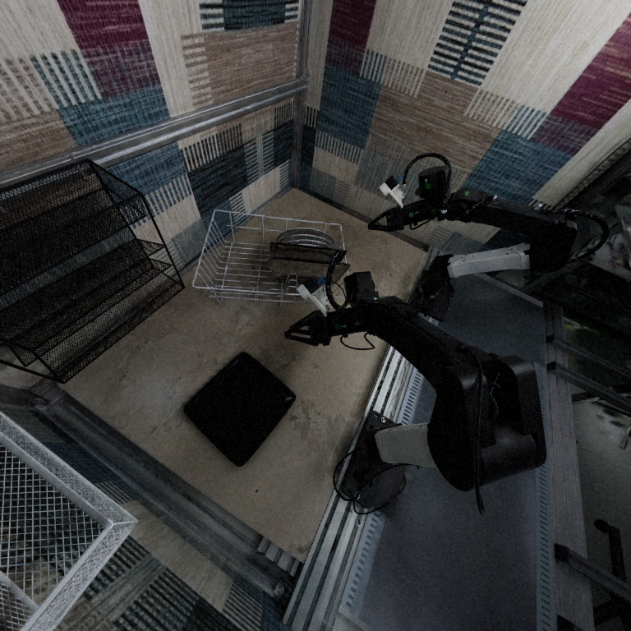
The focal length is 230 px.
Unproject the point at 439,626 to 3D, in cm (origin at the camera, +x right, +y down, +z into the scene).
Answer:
(24.4, 61.0, 45.1)

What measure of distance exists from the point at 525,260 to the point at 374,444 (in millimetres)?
611

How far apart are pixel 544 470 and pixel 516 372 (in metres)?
0.690

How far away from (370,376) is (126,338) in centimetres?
69.7

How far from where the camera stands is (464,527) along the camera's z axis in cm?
53.8

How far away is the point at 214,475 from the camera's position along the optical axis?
1.689 ft

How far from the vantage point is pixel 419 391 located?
68.9 centimetres

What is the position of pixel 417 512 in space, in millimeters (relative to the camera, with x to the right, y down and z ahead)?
(239, 461, 538)

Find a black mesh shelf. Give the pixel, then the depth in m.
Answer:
(145, 260), 0.619 m

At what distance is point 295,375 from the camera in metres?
0.654

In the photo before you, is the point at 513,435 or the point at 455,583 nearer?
the point at 513,435

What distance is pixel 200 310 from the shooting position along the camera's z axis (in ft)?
2.331

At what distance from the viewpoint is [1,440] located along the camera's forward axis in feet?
0.657

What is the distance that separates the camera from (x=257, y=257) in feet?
2.808

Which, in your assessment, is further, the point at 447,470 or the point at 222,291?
the point at 222,291

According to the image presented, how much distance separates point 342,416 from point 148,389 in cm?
50.3

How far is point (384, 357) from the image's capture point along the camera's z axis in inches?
28.66

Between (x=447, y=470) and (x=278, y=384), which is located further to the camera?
(x=278, y=384)

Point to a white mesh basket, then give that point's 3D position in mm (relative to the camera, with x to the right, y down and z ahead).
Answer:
(59, 483), at (-213, 140, 191)
